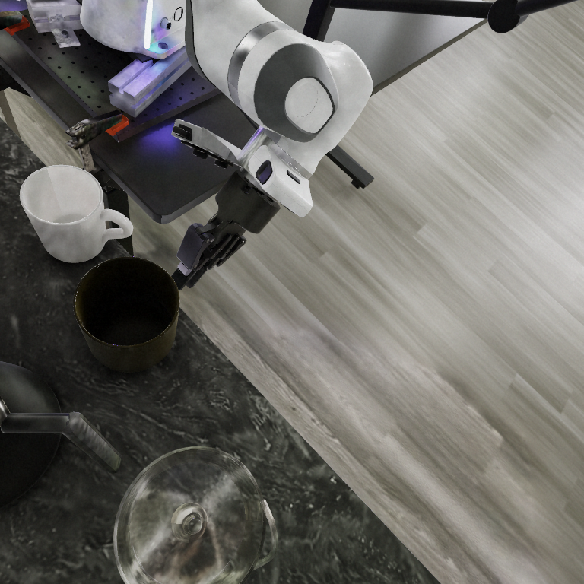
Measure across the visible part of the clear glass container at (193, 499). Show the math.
Actual size ≈ 13.2 cm
Edge pixels: (116, 514), (272, 514)
Size in the image = 272 - 116 = 156 px
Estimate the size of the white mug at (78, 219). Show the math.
Actual size ≈ 10.1 cm
Edge pixels: (47, 166), (98, 253)
Size in the image = sqrt((98 - 47)^2 + (253 - 166)^2) = 101 px
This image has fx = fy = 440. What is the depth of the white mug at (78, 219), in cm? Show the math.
Depth = focal length * actual size / size in the image = 440 * 10.1 / 101 = 44.0 cm
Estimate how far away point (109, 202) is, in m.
1.014
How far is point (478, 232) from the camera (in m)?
1.962
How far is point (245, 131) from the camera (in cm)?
79.6
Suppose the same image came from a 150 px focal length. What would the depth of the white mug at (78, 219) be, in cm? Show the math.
Depth = focal length * actual size / size in the image = 150 * 10.1 / 101 = 15.0 cm
